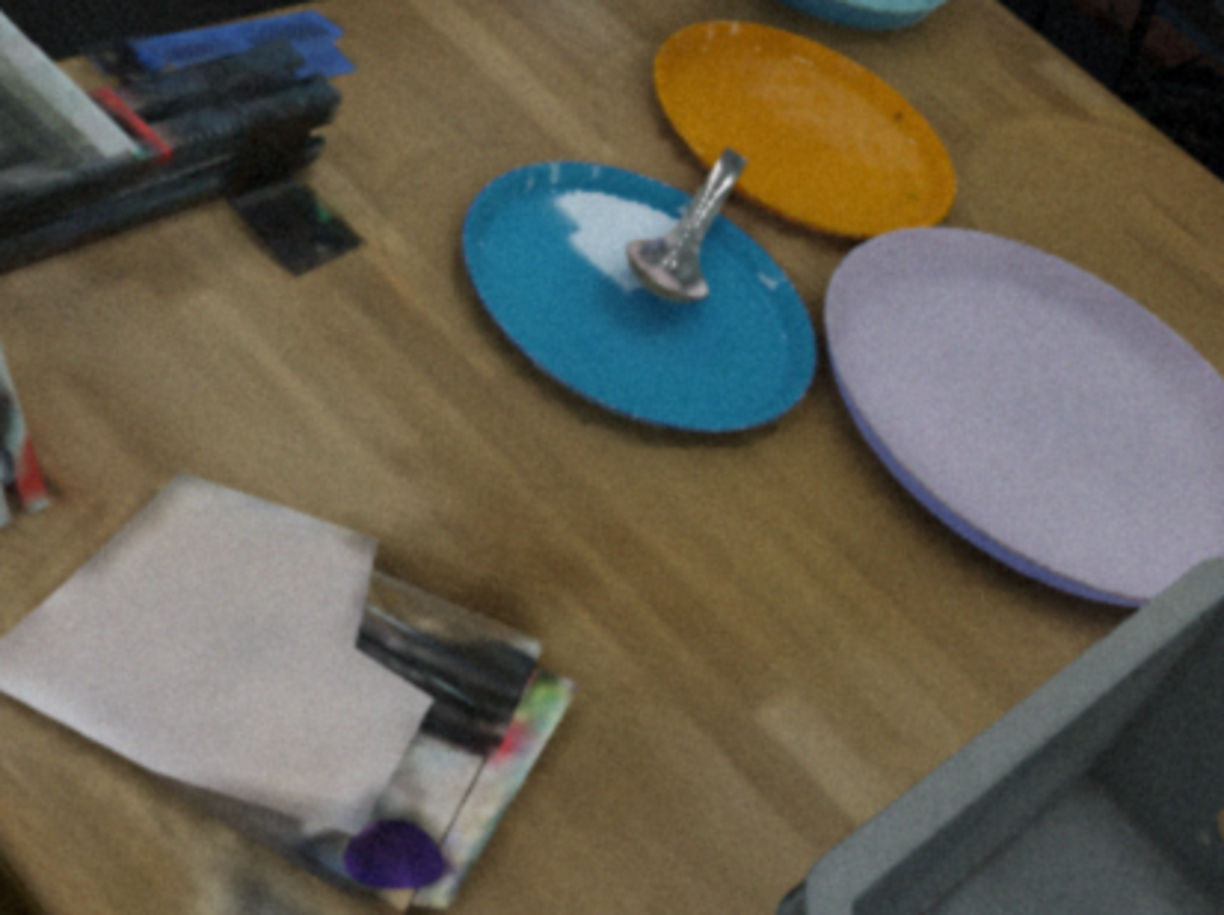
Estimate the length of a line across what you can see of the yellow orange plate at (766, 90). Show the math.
True size ≈ 17.8 cm
Edges: (655, 58), (951, 205)
Apparent size = √((951 − 655)² + (205 − 58)²) = 330 px
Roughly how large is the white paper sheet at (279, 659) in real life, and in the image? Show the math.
True size ≈ 13.4 cm
Edges: (62, 585), (426, 710)
Apparent size = √((426 − 62)² + (710 − 585)²) = 385 px
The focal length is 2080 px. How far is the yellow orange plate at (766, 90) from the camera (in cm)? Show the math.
Distance from the camera = focal length × true size / apparent size = 2080 × 17.8 / 330 = 112.2 cm
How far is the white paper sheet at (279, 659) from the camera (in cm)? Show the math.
Distance from the camera = focal length × true size / apparent size = 2080 × 13.4 / 385 = 72.4 cm
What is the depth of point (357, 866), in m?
0.685
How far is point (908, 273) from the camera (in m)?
1.065
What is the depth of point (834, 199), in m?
1.092
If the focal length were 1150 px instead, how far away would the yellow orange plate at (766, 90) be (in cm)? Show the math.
Distance from the camera = focal length × true size / apparent size = 1150 × 17.8 / 330 = 62.0 cm
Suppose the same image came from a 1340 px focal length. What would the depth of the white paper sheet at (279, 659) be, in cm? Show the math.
Distance from the camera = focal length × true size / apparent size = 1340 × 13.4 / 385 = 46.6 cm
